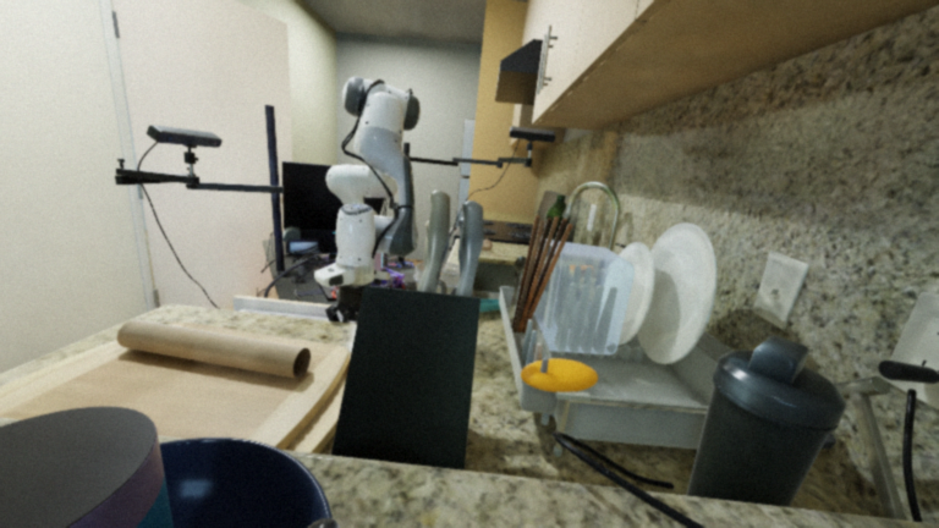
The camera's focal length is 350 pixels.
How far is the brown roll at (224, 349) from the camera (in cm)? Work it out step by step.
Actual span ≈ 28.5 cm
Opposite edges: (118, 331), (309, 364)
Span in pixels = √((309 − 118)² + (364 − 331)²) = 194 px
Distance from the camera = focal length × actual span ÷ span in pixels = 350 × 28.5 ÷ 194 = 51.4 cm
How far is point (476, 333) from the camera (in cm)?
36.2
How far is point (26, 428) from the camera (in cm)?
13.2
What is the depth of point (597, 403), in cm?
43.6
